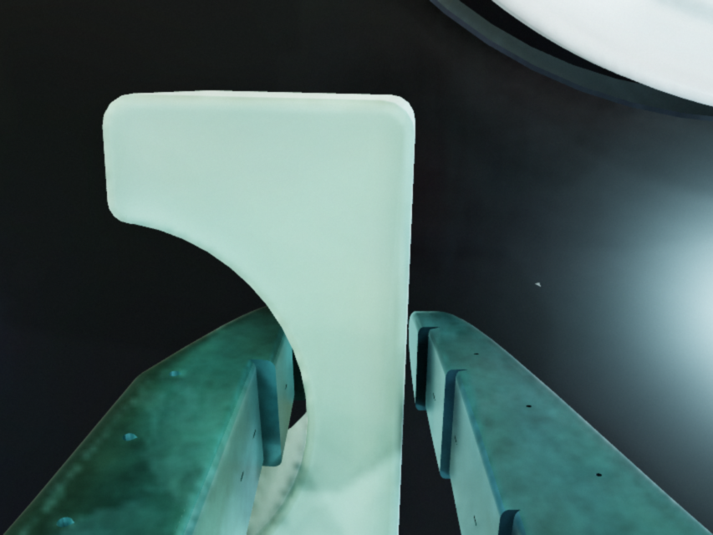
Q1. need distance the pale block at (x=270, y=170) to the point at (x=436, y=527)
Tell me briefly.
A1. Approximately 0.140 metres.

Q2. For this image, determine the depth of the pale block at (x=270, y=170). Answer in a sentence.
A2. I'd say 0.065 metres.

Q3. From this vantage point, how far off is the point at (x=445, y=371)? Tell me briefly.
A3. Depth: 0.072 metres.

